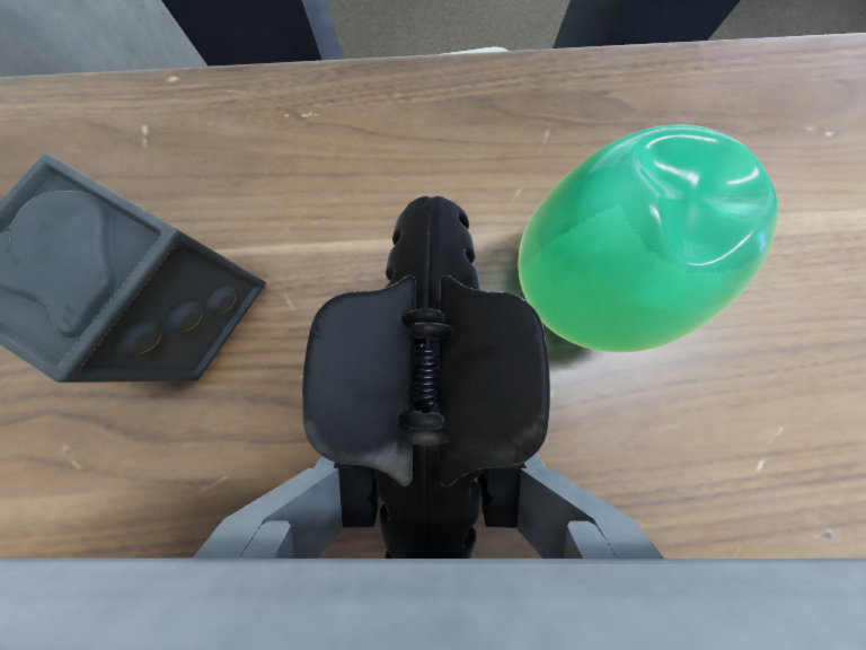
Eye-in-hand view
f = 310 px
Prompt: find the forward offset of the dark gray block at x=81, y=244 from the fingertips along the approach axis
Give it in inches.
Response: 0.4 in

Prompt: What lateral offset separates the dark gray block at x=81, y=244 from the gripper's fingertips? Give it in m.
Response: Left: 0.105 m

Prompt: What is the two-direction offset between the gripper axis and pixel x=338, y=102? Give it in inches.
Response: Left: 1.9 in; up: 5.6 in

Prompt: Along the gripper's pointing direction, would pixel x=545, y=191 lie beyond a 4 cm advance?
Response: Yep

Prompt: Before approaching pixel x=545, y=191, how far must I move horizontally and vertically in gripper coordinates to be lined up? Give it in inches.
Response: Right: 2.3 in; up: 3.7 in

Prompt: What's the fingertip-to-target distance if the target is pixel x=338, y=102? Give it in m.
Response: 0.180 m

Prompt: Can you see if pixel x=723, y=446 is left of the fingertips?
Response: Nope

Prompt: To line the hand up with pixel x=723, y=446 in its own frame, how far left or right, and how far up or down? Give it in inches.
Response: Right: 5.1 in; down: 0.8 in

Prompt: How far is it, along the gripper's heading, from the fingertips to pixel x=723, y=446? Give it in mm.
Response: 34 mm

